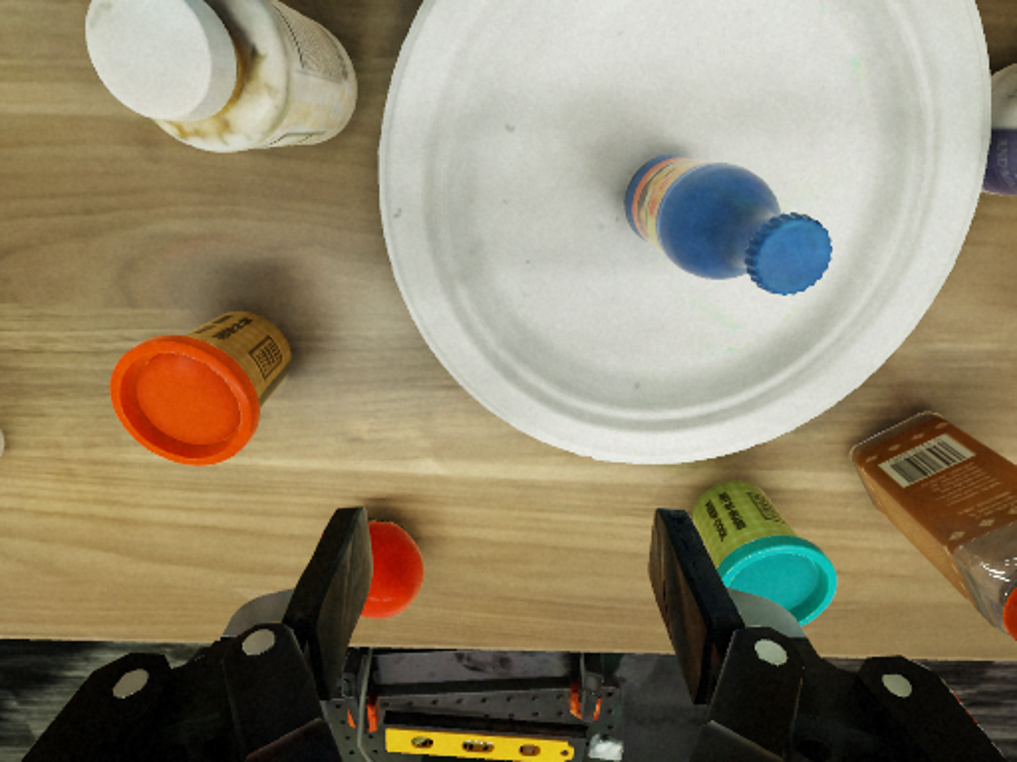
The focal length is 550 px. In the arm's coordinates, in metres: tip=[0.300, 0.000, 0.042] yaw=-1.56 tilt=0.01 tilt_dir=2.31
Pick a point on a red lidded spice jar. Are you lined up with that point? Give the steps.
Red lidded spice jar: pixel (922, 485)
Spot straight below the gripper: (511, 377)
Gap right in the picture ≈ 0.170 m
Gap up in the picture ≈ -0.039 m
Picture right, in the arm's axes = (cos(yaw), sin(yaw)) = (cos(-1.56), sin(-1.56)) = (0.011, -1.000)
Picture up, in the arm's axes = (-sin(yaw), cos(yaw)) = (1.000, 0.011)
Move = gap right * picture right + gap up * picture up = 0.170 * (0.011, -1.000) + (-0.039) * (1.000, 0.011) = (-0.037, -0.170) m
Target = tip + move = (0.300, 0.000) + (-0.037, -0.170) = (0.263, -0.170) m
Distance to move = sqrt((-0.037)^2 + (-0.170)^2) = 0.174 m
Lined up (within 0.02 m)? 0.174 >= 0.02, so no
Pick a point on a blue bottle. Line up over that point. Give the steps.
Blue bottle: pixel (700, 201)
Spot straight below the gripper: (511, 377)
Gap right in the picture ≈ 0.051 m
Gap up in the picture ≈ 0.077 m
Picture right, in the arm's axes = (cos(yaw), sin(yaw)) = (cos(-1.56), sin(-1.56)) = (0.011, -1.000)
Picture up, in the arm's axes = (-sin(yaw), cos(yaw)) = (1.000, 0.011)
Move = gap right * picture right + gap up * picture up = 0.051 * (0.011, -1.000) + 0.077 * (1.000, 0.011) = (0.078, -0.050) m
Target = tip + move = (0.300, 0.000) + (0.078, -0.050) = (0.378, -0.050) m
Distance to move = sqrt(0.078^2 + (-0.050)^2) = 0.093 m
Lined up to begin with (within 0.02 m)? 0.093 >= 0.02, so no
